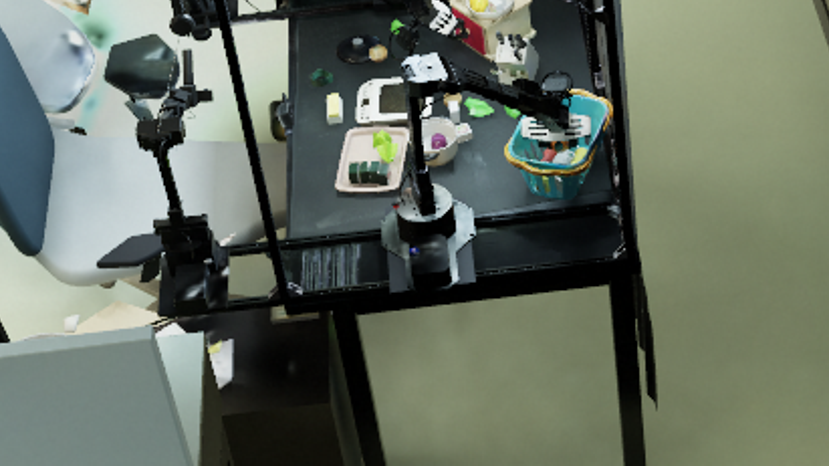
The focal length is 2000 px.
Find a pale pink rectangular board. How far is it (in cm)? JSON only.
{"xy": [351, 150], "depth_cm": 468.6}
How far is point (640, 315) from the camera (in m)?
4.65
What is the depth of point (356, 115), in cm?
478.5
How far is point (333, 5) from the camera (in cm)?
511.5
